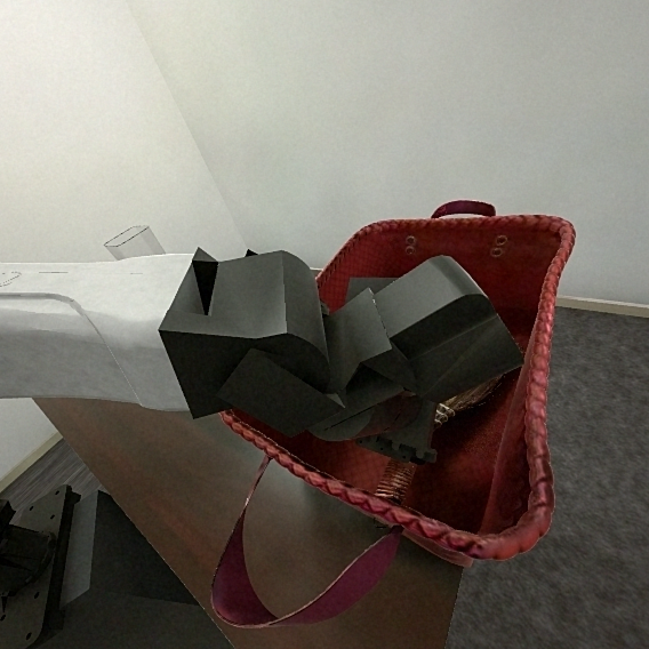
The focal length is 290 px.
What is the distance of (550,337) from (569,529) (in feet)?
3.08

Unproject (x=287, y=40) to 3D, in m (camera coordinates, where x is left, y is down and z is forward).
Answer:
(0.156, -1.158, 1.249)

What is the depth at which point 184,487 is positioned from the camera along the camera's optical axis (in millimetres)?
409

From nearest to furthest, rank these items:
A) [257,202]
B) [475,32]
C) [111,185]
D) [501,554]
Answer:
1. [501,554]
2. [475,32]
3. [111,185]
4. [257,202]

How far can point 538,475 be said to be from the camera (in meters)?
0.17

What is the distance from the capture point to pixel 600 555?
2.467 feet

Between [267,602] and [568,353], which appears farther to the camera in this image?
[568,353]

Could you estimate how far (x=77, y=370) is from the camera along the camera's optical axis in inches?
4.71

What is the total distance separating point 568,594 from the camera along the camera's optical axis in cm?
71.5

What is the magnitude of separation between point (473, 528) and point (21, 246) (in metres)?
1.99

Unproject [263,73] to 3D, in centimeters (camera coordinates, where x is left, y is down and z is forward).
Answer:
(28.5, -114.7, 139.0)

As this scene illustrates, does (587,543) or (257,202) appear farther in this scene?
(257,202)

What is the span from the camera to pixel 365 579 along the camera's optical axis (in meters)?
0.17

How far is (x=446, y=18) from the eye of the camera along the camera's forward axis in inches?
38.41

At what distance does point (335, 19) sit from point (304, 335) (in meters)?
1.50

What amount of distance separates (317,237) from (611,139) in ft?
4.35

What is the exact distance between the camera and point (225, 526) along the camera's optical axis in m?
0.36

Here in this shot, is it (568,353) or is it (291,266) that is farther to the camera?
(568,353)

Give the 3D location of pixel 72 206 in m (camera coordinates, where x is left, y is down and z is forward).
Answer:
(1.286, -0.598, 1.477)

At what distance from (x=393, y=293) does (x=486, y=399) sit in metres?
0.32

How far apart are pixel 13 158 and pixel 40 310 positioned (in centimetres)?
188.4

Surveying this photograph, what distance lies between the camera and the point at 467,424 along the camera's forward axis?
0.37m

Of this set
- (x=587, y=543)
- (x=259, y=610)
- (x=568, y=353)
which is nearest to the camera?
(x=259, y=610)
